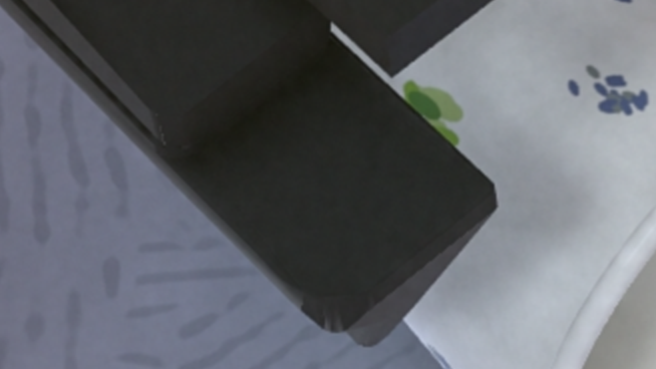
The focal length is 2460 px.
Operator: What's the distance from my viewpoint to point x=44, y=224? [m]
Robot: roughly 0.354 m
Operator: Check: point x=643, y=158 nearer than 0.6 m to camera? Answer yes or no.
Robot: yes
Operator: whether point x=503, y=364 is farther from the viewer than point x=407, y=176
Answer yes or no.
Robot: yes
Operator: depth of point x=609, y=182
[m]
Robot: roughly 0.281 m
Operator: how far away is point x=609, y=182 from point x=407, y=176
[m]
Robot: roughly 0.064 m
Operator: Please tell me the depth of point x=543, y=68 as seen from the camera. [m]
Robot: roughly 0.292 m
